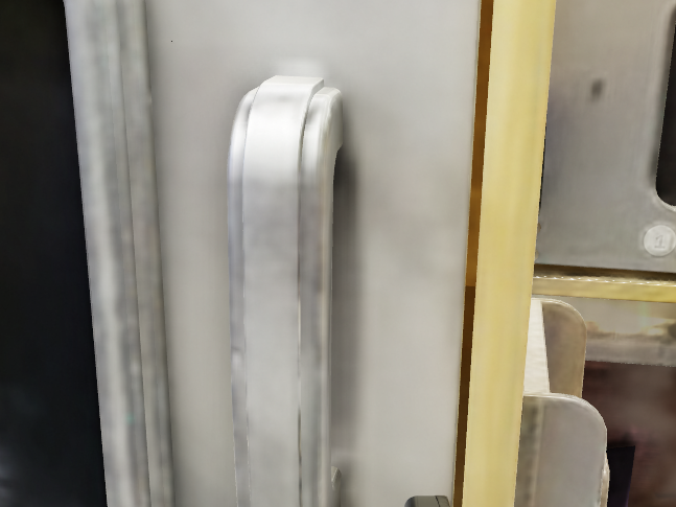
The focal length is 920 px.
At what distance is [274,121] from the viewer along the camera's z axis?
173 mm

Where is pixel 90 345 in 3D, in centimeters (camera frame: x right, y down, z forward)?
(-5.8, 2.2, 22.0)

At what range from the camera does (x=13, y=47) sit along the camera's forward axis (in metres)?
0.20

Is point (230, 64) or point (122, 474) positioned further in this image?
point (122, 474)

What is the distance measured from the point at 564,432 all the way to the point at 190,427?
0.09 m

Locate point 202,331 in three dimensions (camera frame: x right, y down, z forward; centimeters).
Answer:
(-3.1, 1.8, 21.4)

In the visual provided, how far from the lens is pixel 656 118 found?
402mm

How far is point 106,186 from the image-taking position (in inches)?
7.75

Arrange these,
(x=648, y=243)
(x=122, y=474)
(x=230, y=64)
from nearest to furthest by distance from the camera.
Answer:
(x=230, y=64), (x=122, y=474), (x=648, y=243)

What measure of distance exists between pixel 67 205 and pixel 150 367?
4.1 cm

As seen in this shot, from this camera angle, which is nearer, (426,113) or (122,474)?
(426,113)

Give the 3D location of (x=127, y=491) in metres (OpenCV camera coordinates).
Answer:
(-0.050, 0.056, 0.219)

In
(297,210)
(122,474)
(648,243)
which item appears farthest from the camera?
(648,243)

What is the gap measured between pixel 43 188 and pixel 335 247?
0.07 m

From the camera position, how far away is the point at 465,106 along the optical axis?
188mm

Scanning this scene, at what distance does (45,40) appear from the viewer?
199mm

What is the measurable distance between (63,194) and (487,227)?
0.09 metres

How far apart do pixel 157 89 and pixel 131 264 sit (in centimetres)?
3.8

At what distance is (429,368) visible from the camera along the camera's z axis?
8.16 inches

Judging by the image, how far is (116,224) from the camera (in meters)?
0.20

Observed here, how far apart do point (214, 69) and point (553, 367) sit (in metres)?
0.15

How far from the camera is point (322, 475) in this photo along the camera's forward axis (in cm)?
19.1
